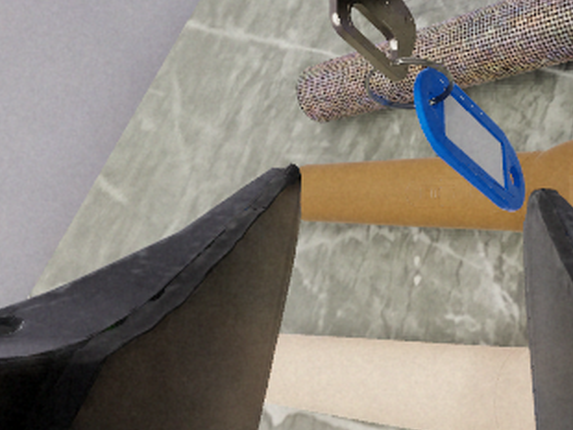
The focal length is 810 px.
Now determine: the surface at <459, 34> or the blue keyring tag at pixel <459, 120>, which is farther from the camera?
surface at <459, 34>
how much farther is the surface at <278, 2> compared to the surface at <431, 325>
(Unit: centimetres) Just the number.
24.6
Estimate how far from the lens the surface at <78, 115> is. (Unit: centimetres) Just the number.
65.7
What distance is the surface at <494, 401> from the camera at? (Unit: centimetres) Just the number.
28.2
I want to know how far the surface at <178, 168> is from the camera. (Unit: centimetres) Just the number.
58.6
how far away is the surface at <402, 360> from the camera in this shot
(Unit: centimetres) Just the number.
32.2
